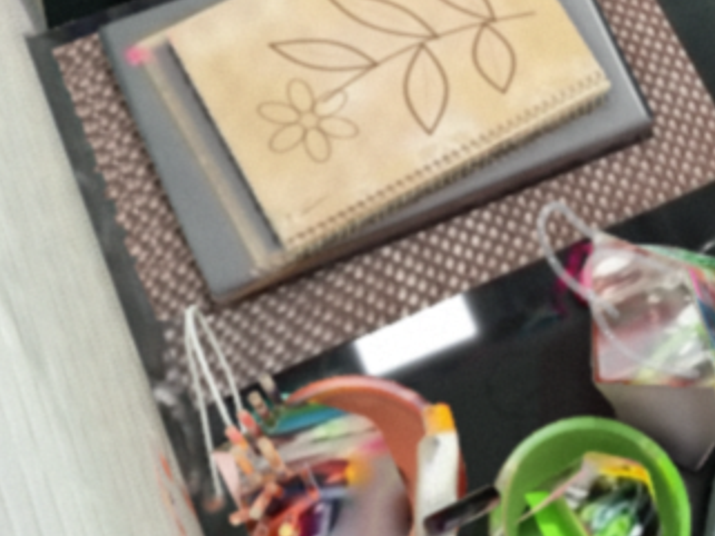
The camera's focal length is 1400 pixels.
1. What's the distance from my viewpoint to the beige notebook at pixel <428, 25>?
106.1 centimeters.
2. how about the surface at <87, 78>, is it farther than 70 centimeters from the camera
Yes.
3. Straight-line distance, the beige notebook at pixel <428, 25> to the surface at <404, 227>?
15.6 centimeters.
